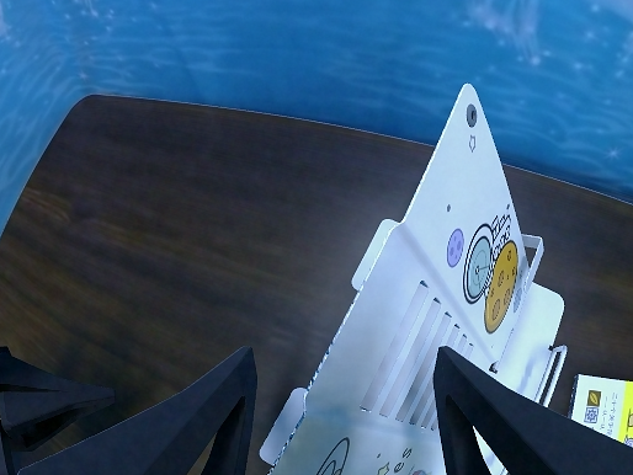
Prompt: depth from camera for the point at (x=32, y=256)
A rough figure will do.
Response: About 34 cm

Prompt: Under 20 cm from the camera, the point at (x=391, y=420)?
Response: Yes

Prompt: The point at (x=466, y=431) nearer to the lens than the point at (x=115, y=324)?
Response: Yes

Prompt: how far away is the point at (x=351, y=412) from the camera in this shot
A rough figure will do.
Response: About 12 cm

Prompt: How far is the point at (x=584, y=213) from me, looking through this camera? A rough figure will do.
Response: About 27 cm

